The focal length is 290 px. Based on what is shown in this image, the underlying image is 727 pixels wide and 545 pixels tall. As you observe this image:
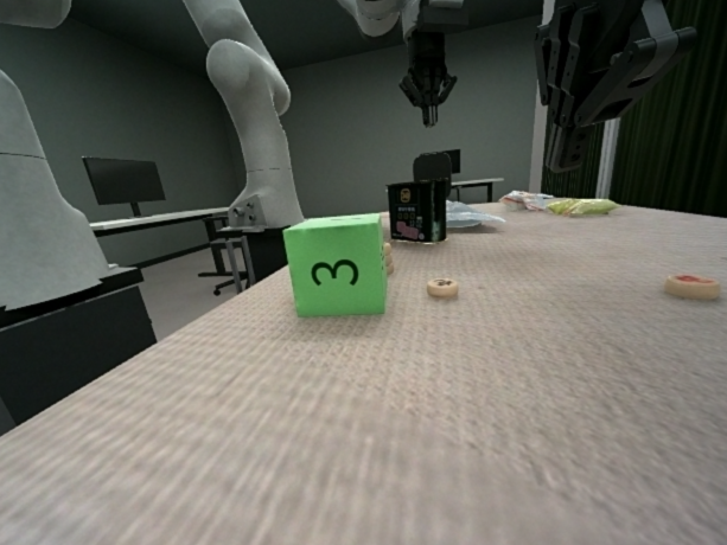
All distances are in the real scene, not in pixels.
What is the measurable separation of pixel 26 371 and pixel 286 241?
0.973 ft

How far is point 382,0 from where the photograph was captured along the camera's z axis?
556 mm

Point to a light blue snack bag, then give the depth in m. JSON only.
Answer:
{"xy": [510, 200], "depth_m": 0.683}

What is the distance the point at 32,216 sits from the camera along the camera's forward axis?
276mm

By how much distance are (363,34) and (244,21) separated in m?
0.27

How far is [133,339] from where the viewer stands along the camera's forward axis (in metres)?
0.35

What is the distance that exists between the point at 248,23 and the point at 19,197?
609mm

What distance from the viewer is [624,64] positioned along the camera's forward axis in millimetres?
155

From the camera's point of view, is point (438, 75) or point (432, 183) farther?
point (438, 75)

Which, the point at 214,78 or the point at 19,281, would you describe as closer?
the point at 19,281

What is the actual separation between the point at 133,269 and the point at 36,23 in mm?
280

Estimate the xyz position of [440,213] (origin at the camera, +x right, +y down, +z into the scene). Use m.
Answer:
(0.109, -0.084, 0.409)

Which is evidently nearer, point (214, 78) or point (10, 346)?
point (10, 346)

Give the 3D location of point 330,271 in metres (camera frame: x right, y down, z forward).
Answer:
(-0.024, -0.001, 0.203)

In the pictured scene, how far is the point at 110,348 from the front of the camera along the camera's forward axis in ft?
1.08

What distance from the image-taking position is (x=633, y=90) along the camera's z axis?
168mm

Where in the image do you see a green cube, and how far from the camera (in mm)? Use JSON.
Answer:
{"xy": [330, 252], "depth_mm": 199}

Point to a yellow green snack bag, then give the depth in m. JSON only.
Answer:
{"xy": [559, 207], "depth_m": 0.580}

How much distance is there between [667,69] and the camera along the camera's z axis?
155 millimetres

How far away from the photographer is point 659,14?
14.6 cm
